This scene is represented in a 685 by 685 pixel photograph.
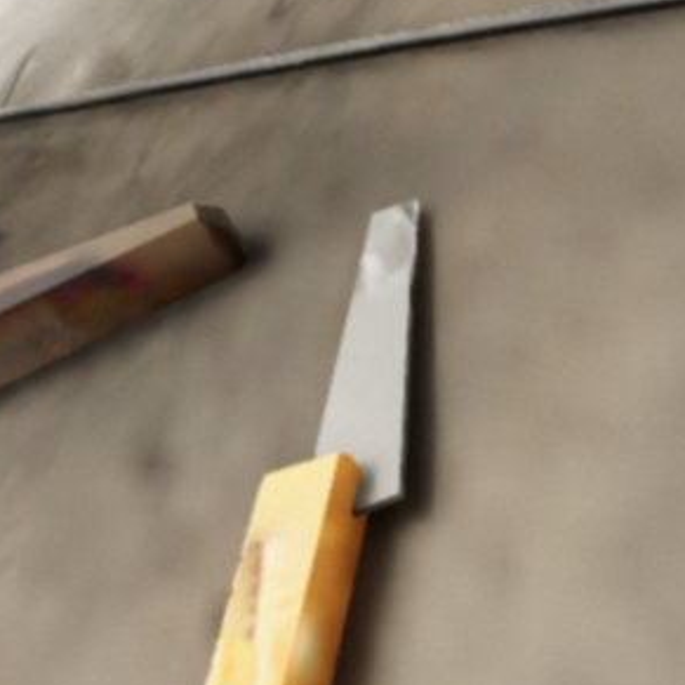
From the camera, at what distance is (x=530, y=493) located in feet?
0.947

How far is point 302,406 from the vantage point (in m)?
0.347

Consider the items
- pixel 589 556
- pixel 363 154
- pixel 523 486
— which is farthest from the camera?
pixel 363 154

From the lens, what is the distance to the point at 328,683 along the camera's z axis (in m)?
0.277

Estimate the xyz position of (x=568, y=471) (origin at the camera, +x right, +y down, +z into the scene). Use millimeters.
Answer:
(44, 25, 288)

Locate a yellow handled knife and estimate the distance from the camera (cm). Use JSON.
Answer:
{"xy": [304, 584], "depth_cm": 28.3}

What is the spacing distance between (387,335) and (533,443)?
0.056 metres

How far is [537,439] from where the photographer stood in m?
0.299

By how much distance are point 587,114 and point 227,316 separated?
10.6 centimetres

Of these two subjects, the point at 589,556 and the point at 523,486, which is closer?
the point at 589,556

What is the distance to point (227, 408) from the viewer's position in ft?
1.188

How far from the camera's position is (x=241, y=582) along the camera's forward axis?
0.293 metres

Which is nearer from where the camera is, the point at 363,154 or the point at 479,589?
the point at 479,589

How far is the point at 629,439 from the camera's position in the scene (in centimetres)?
28.6

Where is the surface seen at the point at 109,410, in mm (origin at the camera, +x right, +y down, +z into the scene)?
(-61, 18, 389)

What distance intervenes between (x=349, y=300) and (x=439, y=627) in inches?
4.50

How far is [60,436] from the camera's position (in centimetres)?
39.2
